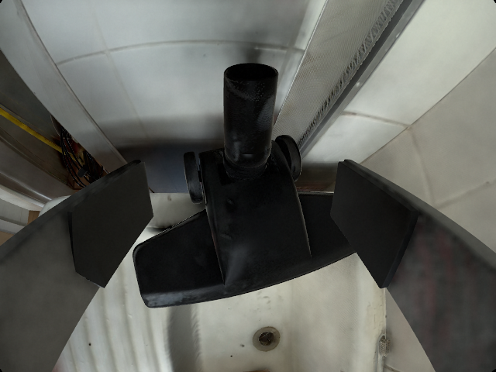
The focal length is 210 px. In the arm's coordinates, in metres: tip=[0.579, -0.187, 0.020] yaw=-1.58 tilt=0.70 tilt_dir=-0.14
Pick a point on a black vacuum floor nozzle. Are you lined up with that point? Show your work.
Black vacuum floor nozzle: pixel (284, 233)
Spot straight below the gripper: (231, 220)
Gap right in the picture ≈ 0.046 m
Gap up in the picture ≈ -0.011 m
Picture right, in the arm's axes = (cos(yaw), sin(yaw)) = (cos(-1.58), sin(-1.58)) = (-0.009, -1.000)
Picture up, in the arm's axes = (-sin(yaw), cos(yaw)) = (1.000, -0.009)
Move = gap right × picture right + gap up × picture up = 0.046 × (-0.009, -1.000) + (-0.011) × (1.000, -0.009) = (-0.011, -0.046) m
Goal = tip + move = (0.579, -0.187) + (-0.011, -0.046) = (0.568, -0.233) m
Distance to move = √((-0.011)² + (-0.046)²) = 0.047 m
Lined up (within 0.02 m)? 0.047 ≥ 0.02, so no
